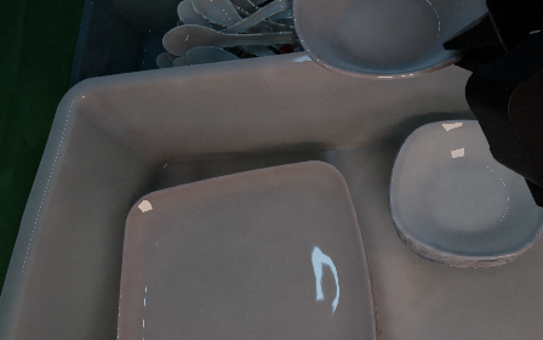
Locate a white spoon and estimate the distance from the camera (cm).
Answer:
(181, 41), 59.4 cm

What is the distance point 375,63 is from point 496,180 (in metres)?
0.180

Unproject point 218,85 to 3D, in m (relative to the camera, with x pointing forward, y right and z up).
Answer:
(0.448, -0.048, 0.077)

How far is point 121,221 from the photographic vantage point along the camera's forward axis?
0.518m

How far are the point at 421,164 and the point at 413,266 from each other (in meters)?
0.100

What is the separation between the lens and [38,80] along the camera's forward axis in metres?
0.539

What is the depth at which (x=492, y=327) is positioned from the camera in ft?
1.381

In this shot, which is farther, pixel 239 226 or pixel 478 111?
pixel 239 226

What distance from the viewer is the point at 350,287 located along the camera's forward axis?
0.427 meters

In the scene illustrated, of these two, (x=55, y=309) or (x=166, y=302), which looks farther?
(x=166, y=302)

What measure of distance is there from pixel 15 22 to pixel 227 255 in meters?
0.328

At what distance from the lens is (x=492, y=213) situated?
0.407 metres

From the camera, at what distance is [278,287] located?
0.448 metres

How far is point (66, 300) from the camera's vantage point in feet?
1.461

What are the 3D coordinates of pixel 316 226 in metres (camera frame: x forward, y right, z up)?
(0.460, 0.043, -0.053)

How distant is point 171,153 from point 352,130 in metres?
0.214

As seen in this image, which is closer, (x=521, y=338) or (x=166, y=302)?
(x=521, y=338)

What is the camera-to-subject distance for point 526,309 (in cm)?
41.8
